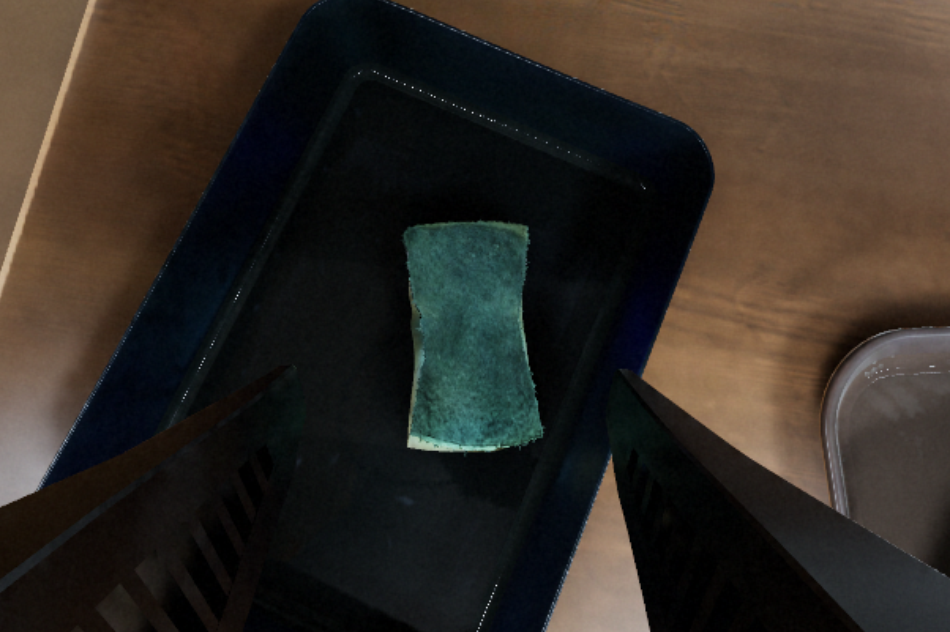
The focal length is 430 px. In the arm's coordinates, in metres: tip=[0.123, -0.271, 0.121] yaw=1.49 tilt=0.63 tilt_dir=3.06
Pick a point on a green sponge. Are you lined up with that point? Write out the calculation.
Green sponge: at (464, 330)
Going straight down, the gripper lands at: (467, 364)
Error right in the image ≈ -0.002 m
Error up in the image ≈ 0.014 m
Image right, in the arm's axes = (cos(yaw), sin(yaw)) = (cos(1.49), sin(1.49)) = (0.081, 0.997)
Image up, in the arm's axes = (-sin(yaw), cos(yaw)) = (-0.997, 0.081)
Move = error right × image right + error up × image up = -0.002 × (0.081, 0.997) + 0.014 × (-0.997, 0.081) = (-0.014, -0.001) m
New position = tip + move = (0.123, -0.271) + (-0.014, -0.001) = (0.109, -0.272) m
Distance to move = √((-0.014)² + (-0.001)²) = 0.014 m
Lined up (within 0.02 m)? 0.014 < 0.02, so yes
